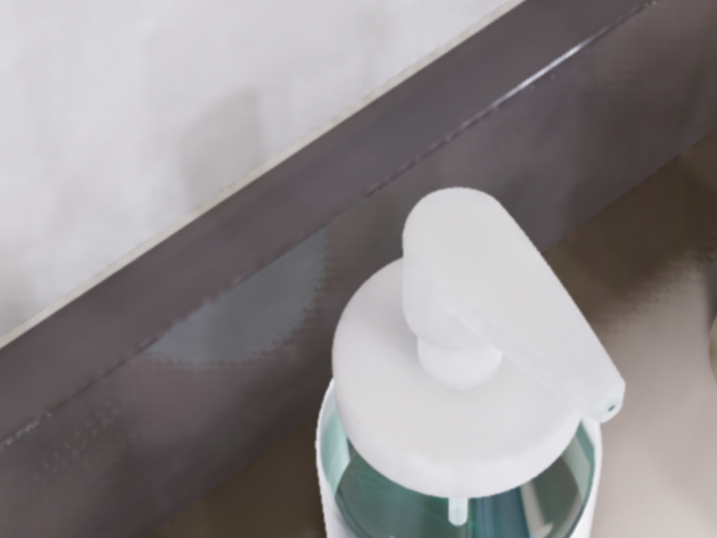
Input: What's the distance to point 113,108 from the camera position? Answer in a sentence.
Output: The z-distance from the camera to point 113,108 is 15.8 inches.
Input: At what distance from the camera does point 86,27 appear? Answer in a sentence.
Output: Measured from the camera, point 86,27 is 14.7 inches away.
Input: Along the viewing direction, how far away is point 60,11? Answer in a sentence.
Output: Looking through the camera, point 60,11 is about 14.4 inches away.
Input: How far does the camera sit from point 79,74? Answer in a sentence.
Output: Relative to the camera, point 79,74 sits at a depth of 15.1 inches.
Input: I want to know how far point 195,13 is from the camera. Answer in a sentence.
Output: Looking through the camera, point 195,13 is about 15.6 inches away.
